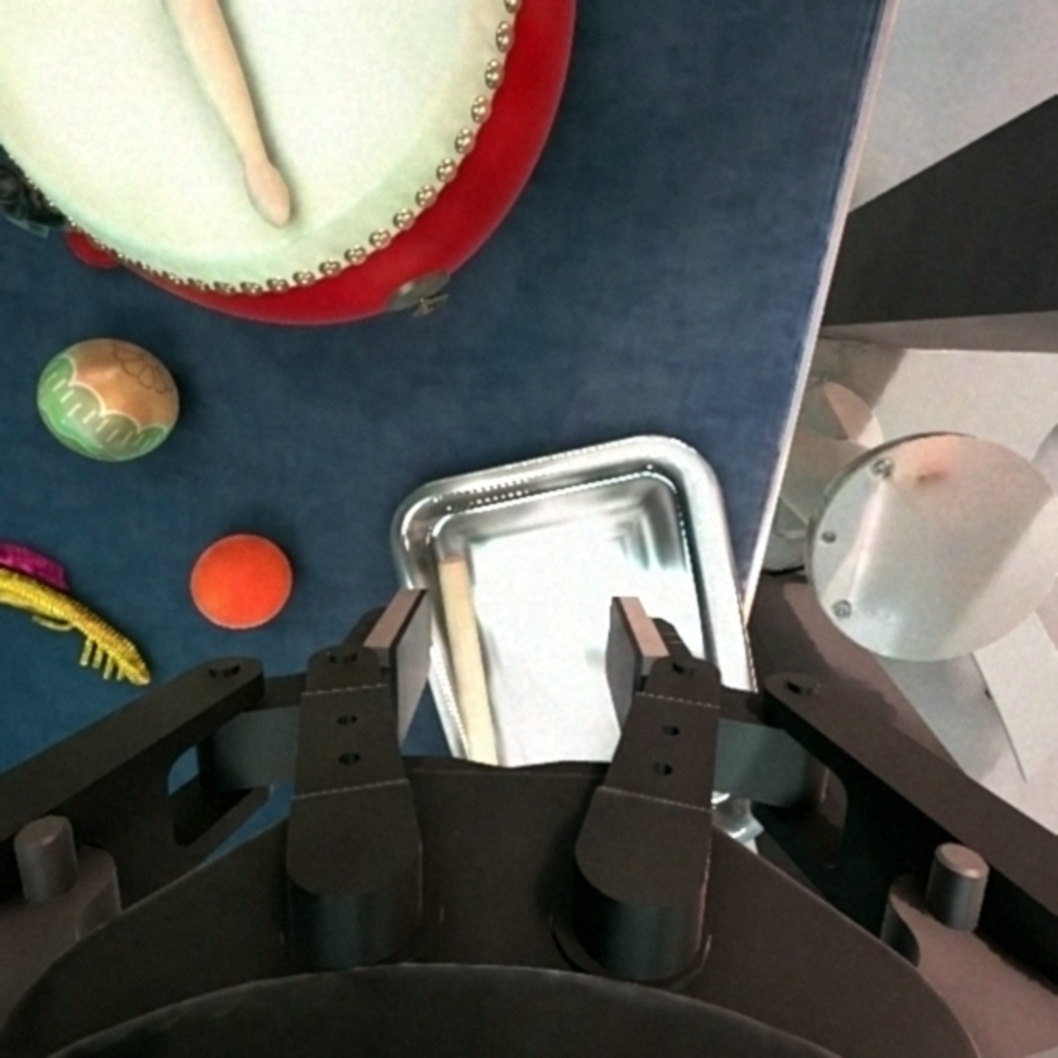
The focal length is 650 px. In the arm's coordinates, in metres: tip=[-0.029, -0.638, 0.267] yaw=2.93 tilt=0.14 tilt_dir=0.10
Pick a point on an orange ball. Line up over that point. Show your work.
Orange ball: at (247, 566)
Going straight down, the gripper lands at: (578, 471)
Error right in the image ~ -0.179 m
Error up in the image ~ -0.058 m
Image right, in the arm's axes = (cos(yaw), sin(yaw)) = (cos(2.93), sin(2.93)) = (-0.978, 0.210)
Image up, in the arm's axes = (-sin(yaw), cos(yaw)) = (-0.210, -0.978)
Move = error right * image right + error up * image up = -0.179 * (-0.978, 0.210) + (-0.058) * (-0.210, -0.978) = (0.187, 0.019) m
New position = tip + move = (-0.029, -0.638) + (0.187, 0.019) = (0.158, -0.619) m
Length of the move = sqrt(0.187**2 + 0.019**2) = 0.188 m
Lined up already (within 0.02 m)? 0.188 >= 0.02, so no
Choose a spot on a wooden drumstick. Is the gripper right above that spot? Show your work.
Wooden drumstick: at (463, 624)
Going straight down, the gripper lands at: (578, 471)
Error right in the image ~ -0.062 m
Error up in the image ~ -0.093 m
Image right, in the arm's axes = (cos(yaw), sin(yaw)) = (cos(2.93), sin(2.93)) = (-0.978, 0.210)
Image up, in the arm's axes = (-sin(yaw), cos(yaw)) = (-0.210, -0.978)
Move = error right * image right + error up * image up = -0.062 * (-0.978, 0.210) + (-0.093) * (-0.210, -0.978) = (0.080, 0.078) m
New position = tip + move = (-0.029, -0.638) + (0.080, 0.078) = (0.051, -0.560) m
Length of the move = sqrt(0.080**2 + 0.078**2) = 0.112 m
Lined up (within 0.02 m)? 0.112 >= 0.02, so no
